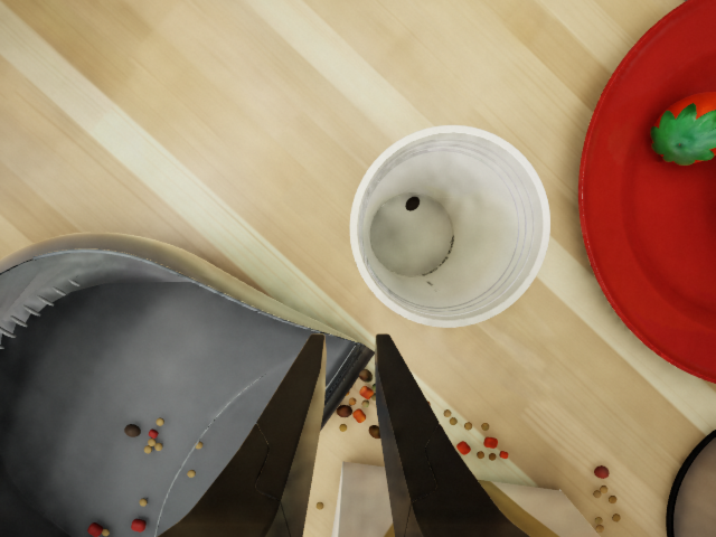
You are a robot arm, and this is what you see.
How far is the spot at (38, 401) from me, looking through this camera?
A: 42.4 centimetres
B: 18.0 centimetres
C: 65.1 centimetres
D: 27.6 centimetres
D
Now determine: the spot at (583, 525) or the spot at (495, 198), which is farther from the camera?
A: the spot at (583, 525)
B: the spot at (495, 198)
A
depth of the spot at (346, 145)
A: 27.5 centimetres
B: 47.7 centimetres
A
